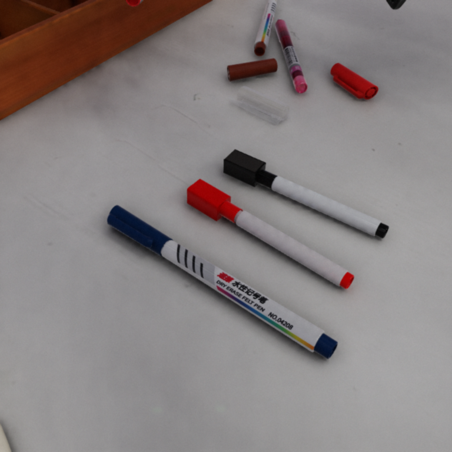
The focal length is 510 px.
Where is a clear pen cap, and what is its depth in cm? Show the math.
Pixel: (253, 96)
Edges: (237, 94), (286, 117)
Size in pixels = √((286 - 237)² + (117 - 94)²) = 54 px
Physical size ≈ 4.1 cm
Depth = focal length · physical size / size in pixels = 510 · 4.1 / 54 = 38.7 cm
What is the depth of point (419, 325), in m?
0.248
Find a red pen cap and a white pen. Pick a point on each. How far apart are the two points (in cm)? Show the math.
Red pen cap: at (202, 191), depth ≈ 29.4 cm
White pen: at (215, 278), depth ≈ 25.3 cm
Difference across the image ≈ 4.7 cm
Depth difference = 29.4 - 25.3 = 4.1 cm
Straight-line distance = √(difference across the image² + depth difference²) = √(4.7² + 4.1²) = 6.2 cm
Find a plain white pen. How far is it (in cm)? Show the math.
Pixel: (288, 243)
Edges: (236, 214), (351, 283)
Size in pixels = √((351 - 236)² + (283 - 214)²) = 134 px
Physical size ≈ 7.3 cm
Depth = focal length · physical size / size in pixels = 510 · 7.3 / 134 = 27.8 cm
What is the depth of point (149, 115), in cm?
36.9
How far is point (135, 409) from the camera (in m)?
0.216
